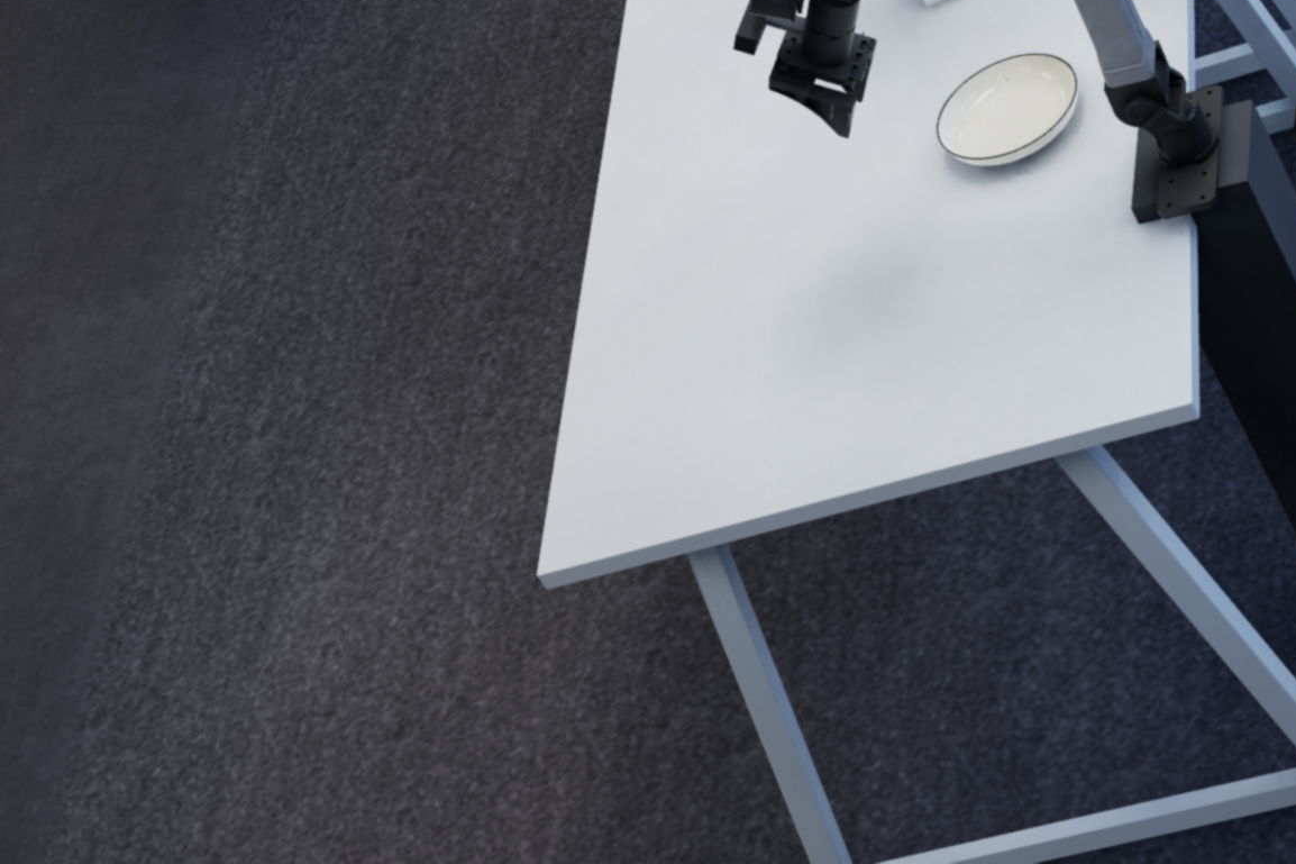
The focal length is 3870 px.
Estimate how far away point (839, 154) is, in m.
4.785
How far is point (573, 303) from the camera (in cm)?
610.2
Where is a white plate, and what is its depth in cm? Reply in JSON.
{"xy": [992, 129], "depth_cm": 466.9}
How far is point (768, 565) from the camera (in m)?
5.466
